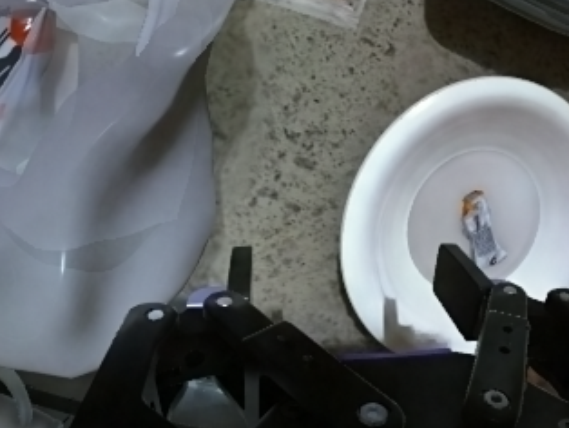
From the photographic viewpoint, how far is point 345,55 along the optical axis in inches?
11.37

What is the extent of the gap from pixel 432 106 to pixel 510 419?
0.224 meters

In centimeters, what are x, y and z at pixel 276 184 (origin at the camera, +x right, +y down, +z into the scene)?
(-0.6, -2.2, 31.6)

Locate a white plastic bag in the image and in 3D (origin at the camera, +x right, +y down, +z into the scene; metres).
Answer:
(93, 173), at (-0.098, -0.022, 0.211)

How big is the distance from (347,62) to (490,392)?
10.11 inches

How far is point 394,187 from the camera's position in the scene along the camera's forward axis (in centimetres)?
28.7

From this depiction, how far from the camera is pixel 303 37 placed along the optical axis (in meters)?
0.284

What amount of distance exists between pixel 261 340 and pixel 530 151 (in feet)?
0.940

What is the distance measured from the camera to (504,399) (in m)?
0.073

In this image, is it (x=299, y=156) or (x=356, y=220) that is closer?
(x=356, y=220)

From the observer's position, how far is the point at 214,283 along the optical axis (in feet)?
1.112

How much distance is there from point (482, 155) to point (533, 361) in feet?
0.698

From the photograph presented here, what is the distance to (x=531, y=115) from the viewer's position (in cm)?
26.6

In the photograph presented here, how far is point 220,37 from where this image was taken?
28.3 cm

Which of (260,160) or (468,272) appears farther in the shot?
(260,160)

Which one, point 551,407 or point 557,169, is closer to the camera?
point 551,407

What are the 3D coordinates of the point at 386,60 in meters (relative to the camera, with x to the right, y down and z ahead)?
(0.072, -0.108, 0.290)

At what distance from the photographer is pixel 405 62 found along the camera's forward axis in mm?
291
